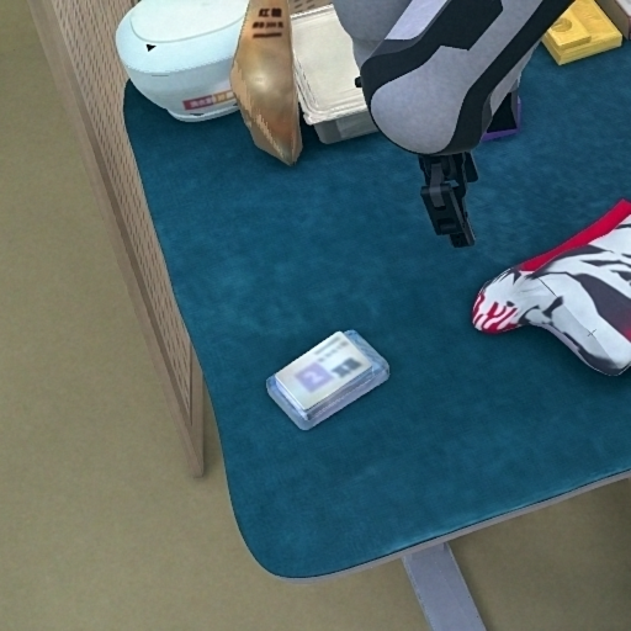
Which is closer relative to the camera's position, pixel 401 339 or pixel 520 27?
pixel 520 27

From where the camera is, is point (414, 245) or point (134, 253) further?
point (134, 253)

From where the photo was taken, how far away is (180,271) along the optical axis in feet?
4.339

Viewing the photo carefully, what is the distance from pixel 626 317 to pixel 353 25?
0.376 metres

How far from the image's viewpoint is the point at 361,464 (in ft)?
3.782

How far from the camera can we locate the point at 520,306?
120.6cm

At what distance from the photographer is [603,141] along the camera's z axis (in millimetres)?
1371

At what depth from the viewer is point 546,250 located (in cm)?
128.5

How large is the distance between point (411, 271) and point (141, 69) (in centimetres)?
36.6

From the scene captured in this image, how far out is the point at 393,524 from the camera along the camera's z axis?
1111mm

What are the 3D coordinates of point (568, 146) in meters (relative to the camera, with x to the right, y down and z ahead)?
(0.268, -0.179, 1.373)

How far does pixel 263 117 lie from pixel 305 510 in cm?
43.8

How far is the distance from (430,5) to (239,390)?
44.6 centimetres

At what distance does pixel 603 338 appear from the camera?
3.798 ft

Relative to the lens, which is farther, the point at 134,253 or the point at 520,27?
the point at 134,253

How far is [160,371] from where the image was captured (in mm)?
1825

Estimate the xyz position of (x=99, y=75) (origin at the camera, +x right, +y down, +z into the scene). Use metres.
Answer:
(-0.266, -0.295, 1.593)
